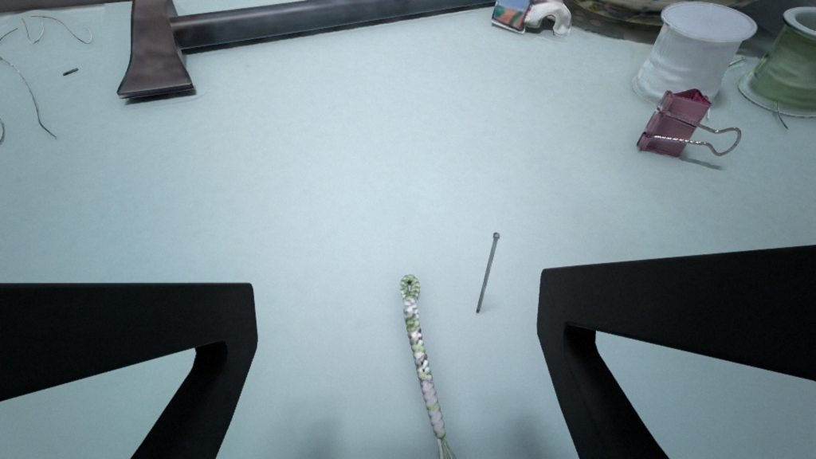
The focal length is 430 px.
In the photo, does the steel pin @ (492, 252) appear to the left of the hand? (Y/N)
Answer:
N
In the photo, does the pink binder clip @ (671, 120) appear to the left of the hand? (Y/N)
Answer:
N
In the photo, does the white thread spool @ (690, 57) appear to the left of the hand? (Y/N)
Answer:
N
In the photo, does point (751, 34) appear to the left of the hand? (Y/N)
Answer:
N
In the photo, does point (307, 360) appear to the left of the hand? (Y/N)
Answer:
Y
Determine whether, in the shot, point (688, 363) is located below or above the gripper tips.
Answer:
below
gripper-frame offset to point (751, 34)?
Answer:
right by 0.186 metres; up by 0.082 metres; forward by 0.165 metres
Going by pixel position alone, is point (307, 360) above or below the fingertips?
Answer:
below
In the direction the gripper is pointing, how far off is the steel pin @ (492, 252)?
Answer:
approx. 0.054 metres
